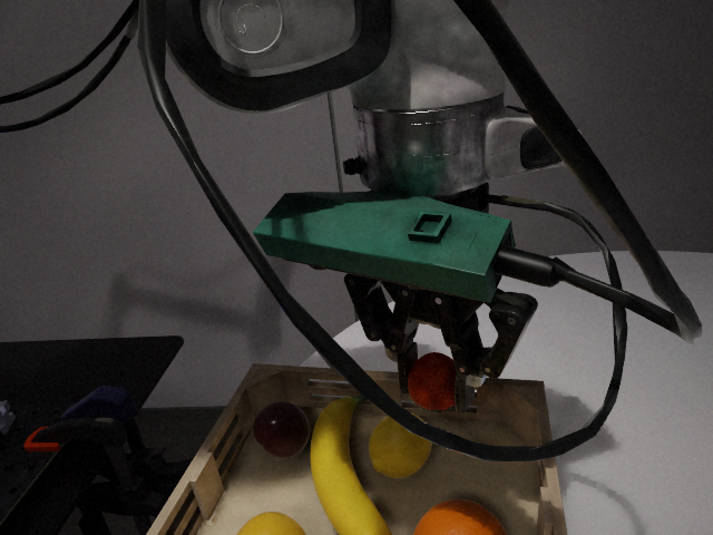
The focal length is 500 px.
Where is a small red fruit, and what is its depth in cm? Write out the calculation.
Position in the image: (428, 380)
Opposite edges: (431, 411), (433, 352)
Apparent size = √((433 − 431)² + (411 − 352)²) = 59 px
Actual size ≈ 4.5 cm
Distance from the camera = focal length × actual size ÷ apparent size = 500 × 4.5 ÷ 59 = 38.1 cm
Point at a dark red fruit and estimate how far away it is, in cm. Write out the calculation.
Position in the image: (290, 434)
Opposite edges: (262, 409), (302, 449)
Apparent size = √((302 − 262)² + (449 − 409)²) = 57 px
Actual size ≈ 5.4 cm
Distance from the camera = focal length × actual size ÷ apparent size = 500 × 5.4 ÷ 57 = 47.4 cm
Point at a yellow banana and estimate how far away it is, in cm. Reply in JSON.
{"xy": [347, 492], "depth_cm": 40.4}
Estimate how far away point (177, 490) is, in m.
0.41
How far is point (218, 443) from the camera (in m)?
0.47
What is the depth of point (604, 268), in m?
0.76
